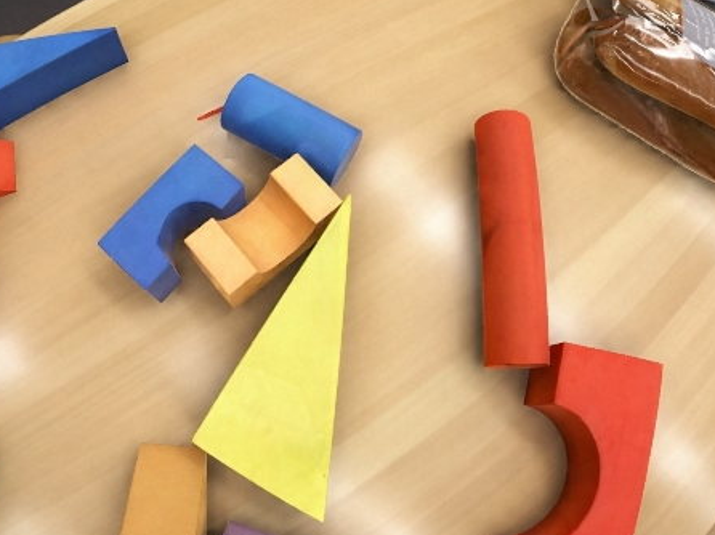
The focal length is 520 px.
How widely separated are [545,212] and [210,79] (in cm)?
23.6

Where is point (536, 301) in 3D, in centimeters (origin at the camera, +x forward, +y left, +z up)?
(26.8, -9.6, -1.9)

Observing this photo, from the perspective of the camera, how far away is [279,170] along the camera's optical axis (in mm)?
264

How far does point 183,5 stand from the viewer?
327mm

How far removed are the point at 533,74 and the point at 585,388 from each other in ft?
0.747

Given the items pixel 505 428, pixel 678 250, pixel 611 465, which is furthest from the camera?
pixel 678 250

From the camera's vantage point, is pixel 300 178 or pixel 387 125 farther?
pixel 387 125

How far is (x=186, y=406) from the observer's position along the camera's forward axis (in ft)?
0.864

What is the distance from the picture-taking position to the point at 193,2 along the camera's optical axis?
0.329m

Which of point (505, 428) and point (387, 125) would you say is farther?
point (387, 125)

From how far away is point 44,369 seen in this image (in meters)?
0.254

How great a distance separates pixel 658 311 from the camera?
1.050 feet

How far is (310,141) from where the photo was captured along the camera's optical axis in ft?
0.896

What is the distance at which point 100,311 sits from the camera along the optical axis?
0.880 ft

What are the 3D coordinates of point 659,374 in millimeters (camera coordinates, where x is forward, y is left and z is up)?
(268, -179, -64)

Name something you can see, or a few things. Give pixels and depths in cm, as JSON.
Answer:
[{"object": "bread loaf", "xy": [670, 79], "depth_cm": 28.7}, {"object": "small orange arch block", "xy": [290, 209], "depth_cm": 26.9}]

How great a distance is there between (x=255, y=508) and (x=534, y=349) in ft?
0.556

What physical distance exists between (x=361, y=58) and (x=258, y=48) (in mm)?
70
